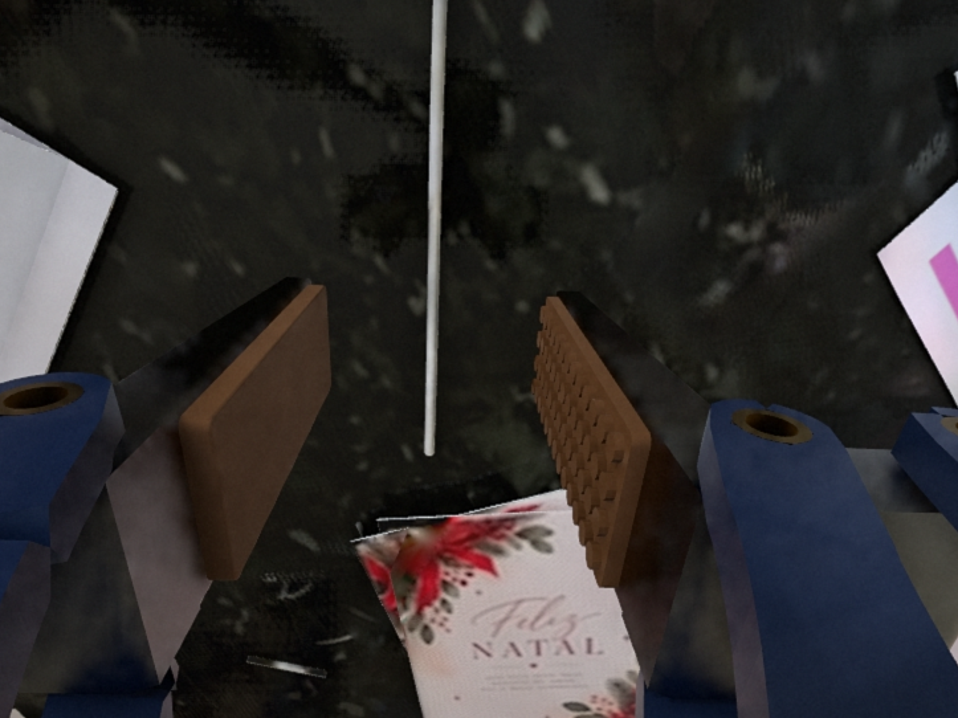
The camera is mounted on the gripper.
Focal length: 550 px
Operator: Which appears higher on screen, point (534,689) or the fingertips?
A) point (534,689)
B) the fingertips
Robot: B
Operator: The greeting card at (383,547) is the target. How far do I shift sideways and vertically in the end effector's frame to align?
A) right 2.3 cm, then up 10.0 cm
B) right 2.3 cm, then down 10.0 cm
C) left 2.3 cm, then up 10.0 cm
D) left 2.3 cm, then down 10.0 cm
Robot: D
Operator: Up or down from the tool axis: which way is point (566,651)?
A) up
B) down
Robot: B
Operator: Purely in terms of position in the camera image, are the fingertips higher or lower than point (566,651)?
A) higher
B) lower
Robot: A
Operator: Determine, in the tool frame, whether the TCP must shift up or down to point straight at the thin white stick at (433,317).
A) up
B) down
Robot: B
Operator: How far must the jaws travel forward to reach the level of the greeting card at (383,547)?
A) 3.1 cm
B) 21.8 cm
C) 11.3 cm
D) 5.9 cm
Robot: D
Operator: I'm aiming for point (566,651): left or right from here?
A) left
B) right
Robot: B
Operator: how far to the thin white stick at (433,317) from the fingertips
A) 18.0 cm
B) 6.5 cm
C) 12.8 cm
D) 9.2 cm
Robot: B
